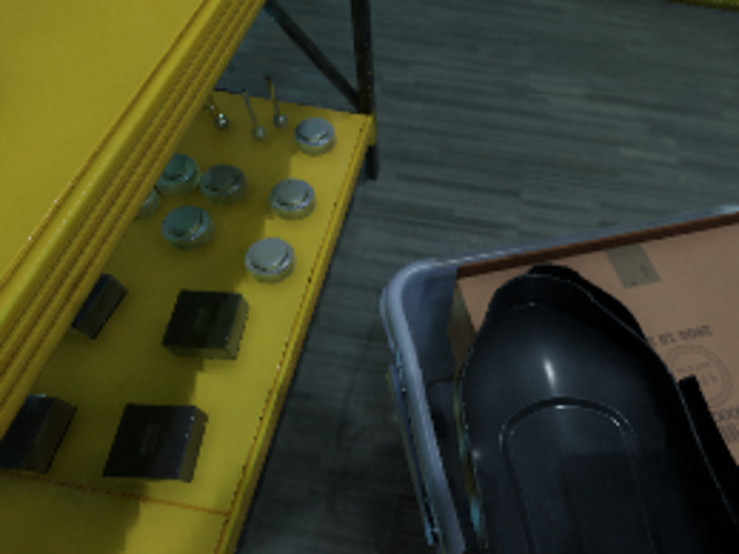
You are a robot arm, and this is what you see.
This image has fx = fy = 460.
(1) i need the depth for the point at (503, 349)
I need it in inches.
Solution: Estimated at 11.3 inches.
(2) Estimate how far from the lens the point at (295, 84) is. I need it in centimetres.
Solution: Depth: 163.2 centimetres.
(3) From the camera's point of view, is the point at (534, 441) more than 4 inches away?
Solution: Yes
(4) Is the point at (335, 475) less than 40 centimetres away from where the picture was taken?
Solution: No
